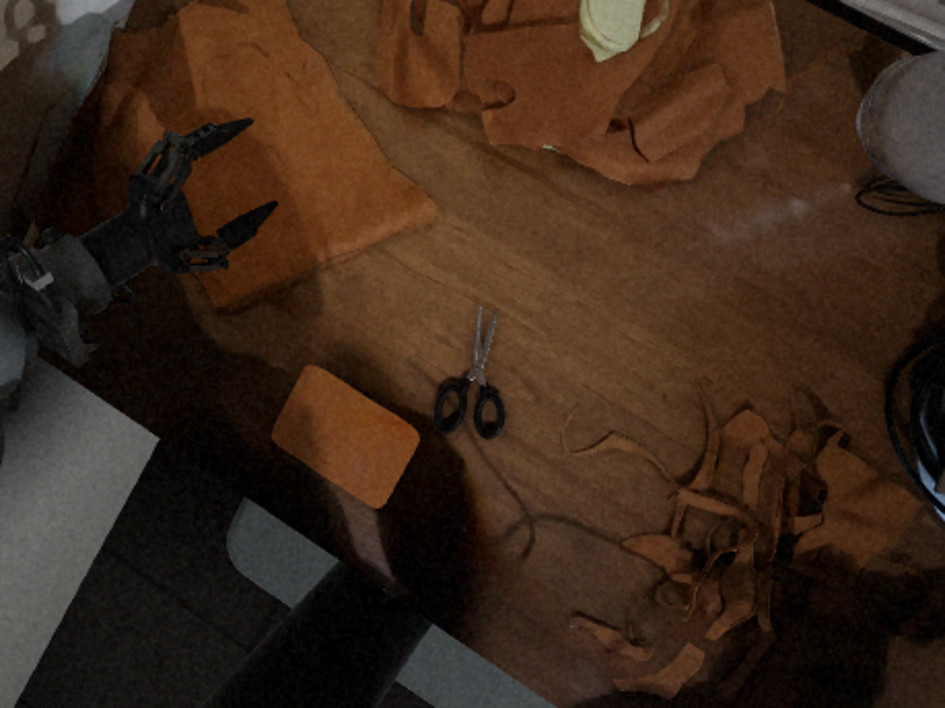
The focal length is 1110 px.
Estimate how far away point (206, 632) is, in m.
2.024
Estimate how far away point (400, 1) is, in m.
0.967
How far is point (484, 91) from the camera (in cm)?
92.7
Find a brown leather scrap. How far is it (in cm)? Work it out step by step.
Pixel: (855, 513)
Opposite edges: (789, 567), (878, 473)
Apparent size = sqrt((878 - 789)^2 + (567 - 473)^2) = 129 px
Real size: about 10.9 cm
Distance from the camera = focal length * real size / apparent size = 1110 * 10.9 / 129 = 93.8 cm
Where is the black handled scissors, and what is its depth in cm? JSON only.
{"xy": [482, 400], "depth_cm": 100.1}
